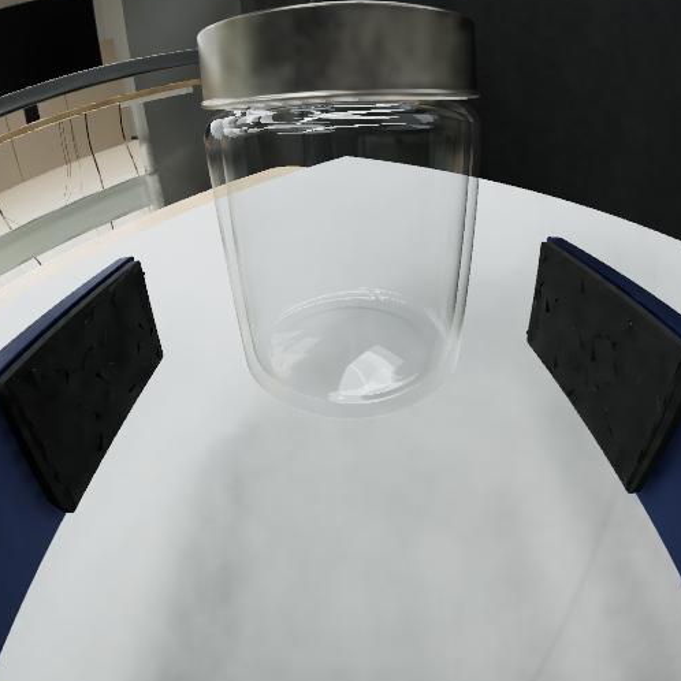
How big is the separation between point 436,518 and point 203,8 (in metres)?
1.997

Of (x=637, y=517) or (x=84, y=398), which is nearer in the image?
(x=84, y=398)

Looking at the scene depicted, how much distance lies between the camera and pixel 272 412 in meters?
0.129

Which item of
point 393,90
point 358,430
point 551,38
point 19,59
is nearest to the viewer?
point 393,90

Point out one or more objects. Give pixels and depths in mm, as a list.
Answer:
- clear glass jar [368, 215]: 87 mm
- silver metal lid [352, 38]: 67 mm

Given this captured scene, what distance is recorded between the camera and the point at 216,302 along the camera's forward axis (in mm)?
185

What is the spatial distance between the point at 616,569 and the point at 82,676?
0.128 m

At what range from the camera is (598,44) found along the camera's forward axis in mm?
712

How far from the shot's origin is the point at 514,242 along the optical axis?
23.0 centimetres

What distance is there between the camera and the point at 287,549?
0.092 m

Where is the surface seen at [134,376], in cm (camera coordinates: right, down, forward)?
(-4.3, 0.7, 8.2)

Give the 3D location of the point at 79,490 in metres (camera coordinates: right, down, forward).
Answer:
(-0.042, 0.024, 0.057)

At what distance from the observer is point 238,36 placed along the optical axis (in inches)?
2.75

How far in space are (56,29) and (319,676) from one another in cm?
177.9

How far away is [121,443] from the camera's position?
0.119 metres

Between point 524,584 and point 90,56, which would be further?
point 90,56

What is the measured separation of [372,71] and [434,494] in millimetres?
97

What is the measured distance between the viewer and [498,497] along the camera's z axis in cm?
10.1
